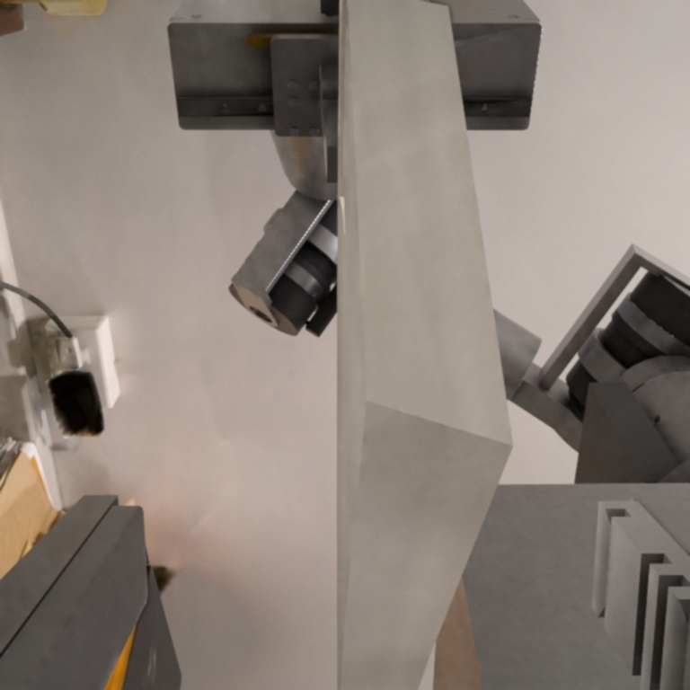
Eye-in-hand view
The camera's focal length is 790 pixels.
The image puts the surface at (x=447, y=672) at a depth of forty centimetres.
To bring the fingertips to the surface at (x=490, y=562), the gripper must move six centimetres right, thirteen centimetres down and twenty-five centimetres forward.
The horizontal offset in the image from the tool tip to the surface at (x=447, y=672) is five centimetres right.
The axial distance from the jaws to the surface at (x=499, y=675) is nineteen centimetres.
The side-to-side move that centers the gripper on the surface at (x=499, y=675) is five centimetres right.
